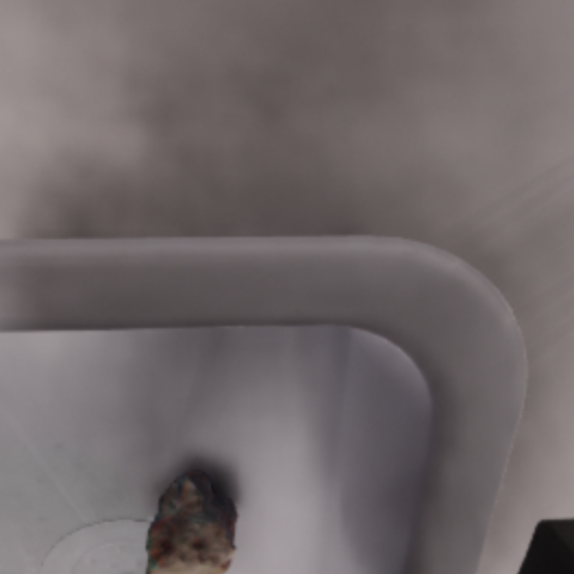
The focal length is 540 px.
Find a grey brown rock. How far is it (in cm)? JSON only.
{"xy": [192, 525], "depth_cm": 16.9}
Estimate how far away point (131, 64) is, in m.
0.080
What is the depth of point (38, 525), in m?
0.192
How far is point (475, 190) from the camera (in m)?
0.091
